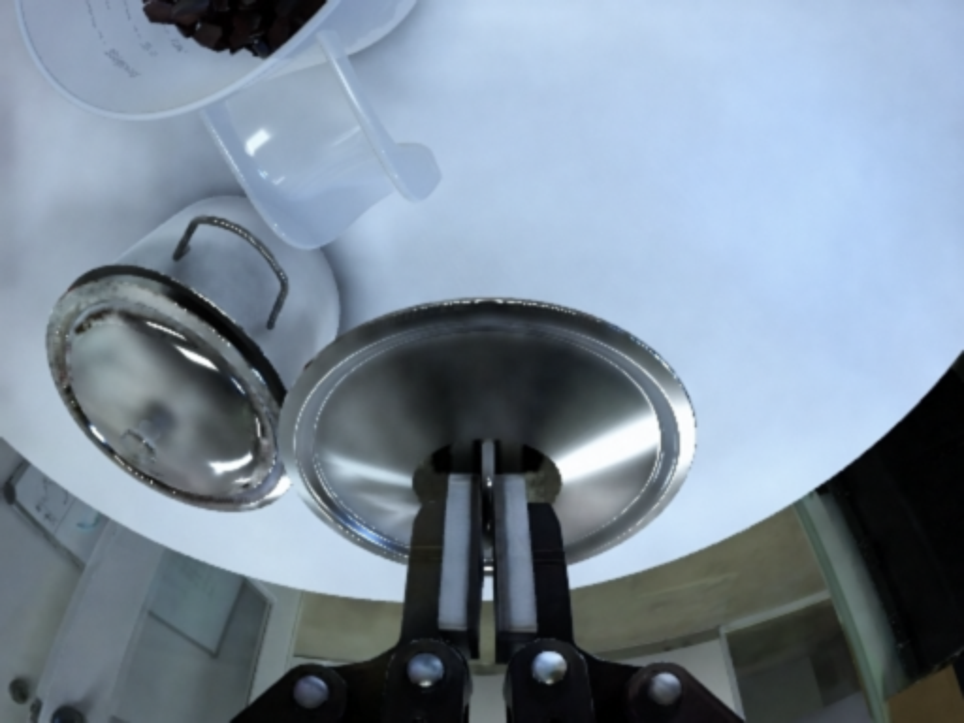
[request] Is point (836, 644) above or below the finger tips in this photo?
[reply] Below
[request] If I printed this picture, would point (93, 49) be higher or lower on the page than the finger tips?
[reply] Higher
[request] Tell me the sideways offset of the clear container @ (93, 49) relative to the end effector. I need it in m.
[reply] Left 0.085 metres
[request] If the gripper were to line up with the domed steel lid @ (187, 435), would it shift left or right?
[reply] Left
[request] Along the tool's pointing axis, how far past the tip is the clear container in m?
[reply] 0.023 metres
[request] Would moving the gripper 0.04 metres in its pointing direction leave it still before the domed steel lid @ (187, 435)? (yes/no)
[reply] No
